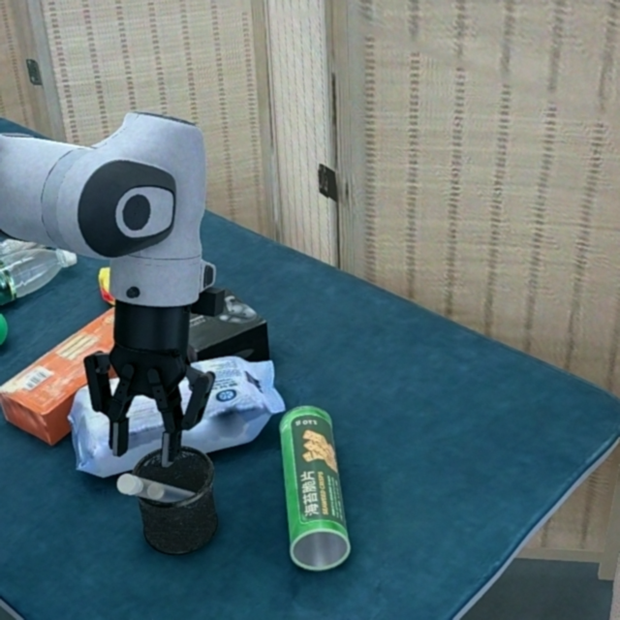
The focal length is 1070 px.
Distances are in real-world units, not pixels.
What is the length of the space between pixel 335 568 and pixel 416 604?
0.098m

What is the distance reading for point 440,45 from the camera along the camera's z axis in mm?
1457

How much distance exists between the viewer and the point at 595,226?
1.599 metres

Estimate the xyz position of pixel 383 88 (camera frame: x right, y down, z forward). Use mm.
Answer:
(103, -311, 1505)

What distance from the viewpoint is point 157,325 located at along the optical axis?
1028mm

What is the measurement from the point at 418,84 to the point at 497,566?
0.680m

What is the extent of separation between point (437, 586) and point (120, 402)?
39.2 centimetres

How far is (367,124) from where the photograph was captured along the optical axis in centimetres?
154.2

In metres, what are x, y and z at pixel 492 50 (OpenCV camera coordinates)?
(0.248, -0.352, 1.453)

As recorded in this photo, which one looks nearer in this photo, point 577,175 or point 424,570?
point 424,570

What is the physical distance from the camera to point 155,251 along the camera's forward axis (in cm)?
100.4

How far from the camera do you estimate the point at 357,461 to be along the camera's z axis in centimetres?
130.2

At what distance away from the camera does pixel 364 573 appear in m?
1.166

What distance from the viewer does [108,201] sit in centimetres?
91.3

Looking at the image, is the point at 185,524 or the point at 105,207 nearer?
the point at 105,207

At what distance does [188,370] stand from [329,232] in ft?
2.260

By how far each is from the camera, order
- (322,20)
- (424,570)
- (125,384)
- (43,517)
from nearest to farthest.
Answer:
(125,384) → (424,570) → (43,517) → (322,20)
